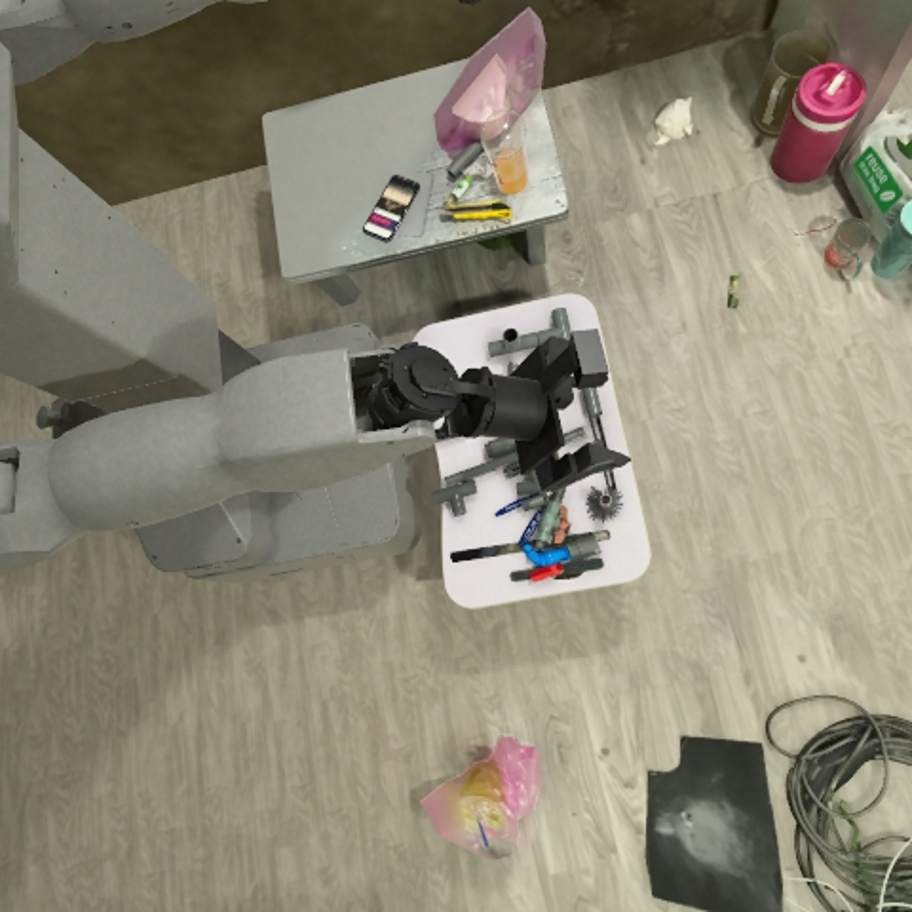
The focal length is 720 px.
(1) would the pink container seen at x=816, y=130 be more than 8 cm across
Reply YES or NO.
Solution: YES
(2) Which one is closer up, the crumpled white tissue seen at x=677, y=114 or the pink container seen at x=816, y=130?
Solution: the pink container
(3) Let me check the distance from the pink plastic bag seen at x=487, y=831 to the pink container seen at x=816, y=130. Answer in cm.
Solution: 161 cm
